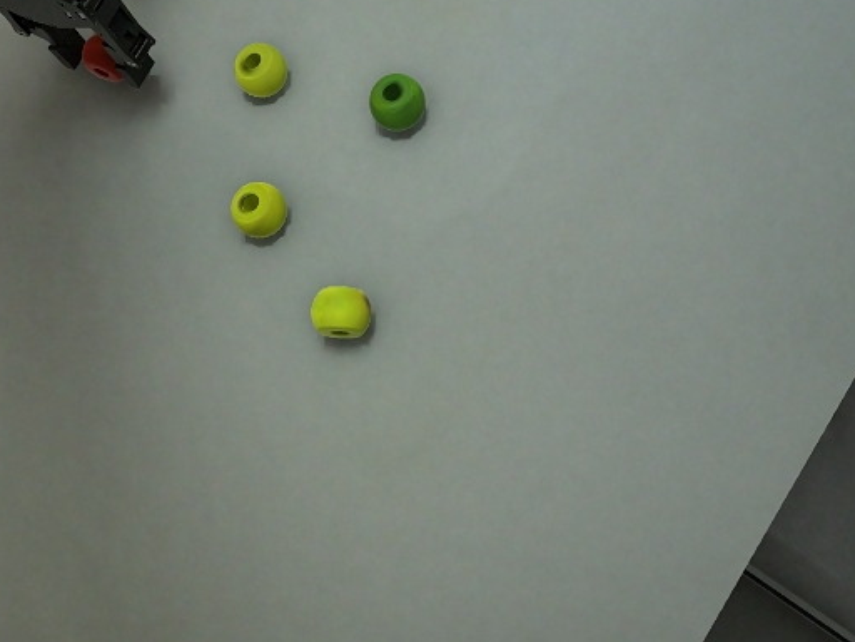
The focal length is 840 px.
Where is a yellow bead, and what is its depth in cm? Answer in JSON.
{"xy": [259, 72], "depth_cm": 44.1}
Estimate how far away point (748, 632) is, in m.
0.963
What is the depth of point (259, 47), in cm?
44.6
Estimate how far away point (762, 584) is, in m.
0.886
